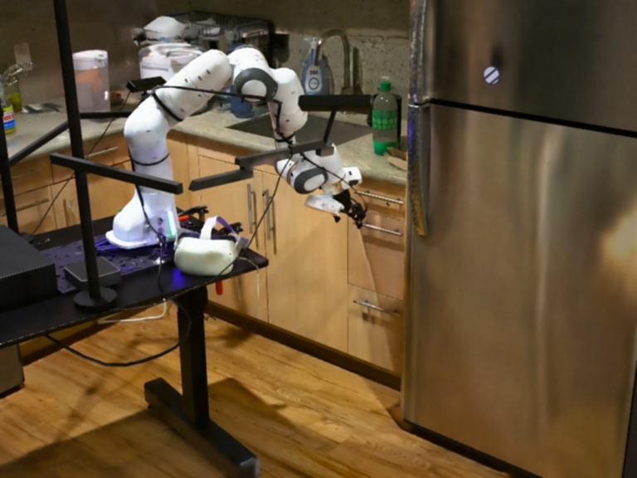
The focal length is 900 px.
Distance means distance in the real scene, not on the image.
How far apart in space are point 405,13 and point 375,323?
1.191 m

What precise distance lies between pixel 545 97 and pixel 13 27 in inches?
94.39

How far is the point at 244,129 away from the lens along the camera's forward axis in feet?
11.952

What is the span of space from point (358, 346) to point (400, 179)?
28.44 inches

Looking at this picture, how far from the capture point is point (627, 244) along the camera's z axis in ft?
7.734

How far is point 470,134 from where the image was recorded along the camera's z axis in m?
2.561

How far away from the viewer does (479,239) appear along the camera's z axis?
265.0cm

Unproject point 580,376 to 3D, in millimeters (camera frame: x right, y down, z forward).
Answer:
(746, 391, 2572)

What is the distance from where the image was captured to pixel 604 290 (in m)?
2.441

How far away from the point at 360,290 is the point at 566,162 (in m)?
1.069

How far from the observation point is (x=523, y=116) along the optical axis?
8.078 ft

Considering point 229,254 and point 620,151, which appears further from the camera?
point 229,254

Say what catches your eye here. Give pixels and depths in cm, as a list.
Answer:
- lidded container (82, 61): 359.6 cm
- faucet (348, 89): 365.6 cm
- dish rack (192, 31): 378.2 cm
- white vr headset (194, 250): 248.5 cm

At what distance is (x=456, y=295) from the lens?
276.8cm

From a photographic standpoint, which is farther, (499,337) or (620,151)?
(499,337)

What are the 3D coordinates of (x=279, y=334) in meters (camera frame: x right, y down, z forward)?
(-0.161, 0.399, 3.756)

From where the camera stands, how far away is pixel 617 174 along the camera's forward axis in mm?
2317

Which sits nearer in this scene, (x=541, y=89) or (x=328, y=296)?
(x=541, y=89)
